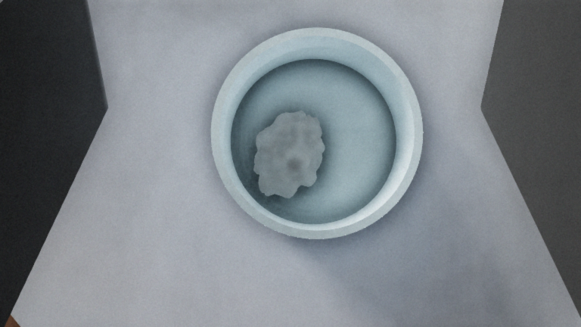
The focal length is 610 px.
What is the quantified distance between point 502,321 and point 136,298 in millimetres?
76

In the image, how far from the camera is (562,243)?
70 mm

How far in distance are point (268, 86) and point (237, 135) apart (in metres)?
0.012

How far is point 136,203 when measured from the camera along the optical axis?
12.8 cm

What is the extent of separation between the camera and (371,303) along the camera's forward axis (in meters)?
0.127

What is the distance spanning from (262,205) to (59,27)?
59mm

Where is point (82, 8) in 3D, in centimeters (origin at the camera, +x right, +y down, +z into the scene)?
(-3.0, -2.2, 8.7)

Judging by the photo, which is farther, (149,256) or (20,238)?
(149,256)

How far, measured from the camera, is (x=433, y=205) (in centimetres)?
12.8

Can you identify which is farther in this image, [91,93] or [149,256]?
[149,256]

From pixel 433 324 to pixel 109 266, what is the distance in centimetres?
6.9

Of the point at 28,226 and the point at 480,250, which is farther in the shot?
the point at 480,250

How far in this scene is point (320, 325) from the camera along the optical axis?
127 millimetres

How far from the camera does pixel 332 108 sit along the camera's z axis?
12.6 cm

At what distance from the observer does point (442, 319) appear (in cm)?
12.7

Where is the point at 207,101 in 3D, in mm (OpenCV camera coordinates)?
(-18, -13, 129)

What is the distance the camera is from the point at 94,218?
128 millimetres
